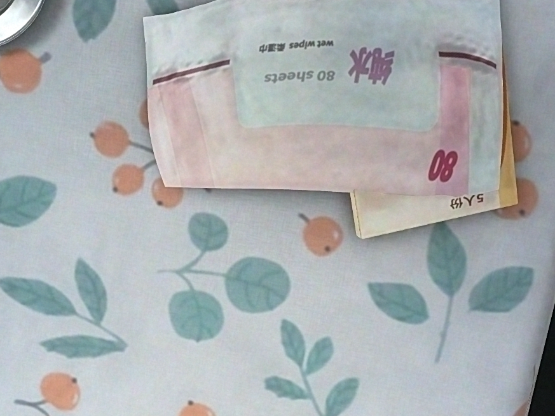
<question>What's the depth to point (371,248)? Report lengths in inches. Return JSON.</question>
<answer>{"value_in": 9.4}</answer>
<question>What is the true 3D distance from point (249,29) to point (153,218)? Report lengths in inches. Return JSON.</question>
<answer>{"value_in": 4.3}</answer>
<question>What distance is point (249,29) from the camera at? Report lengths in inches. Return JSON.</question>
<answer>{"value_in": 8.4}</answer>
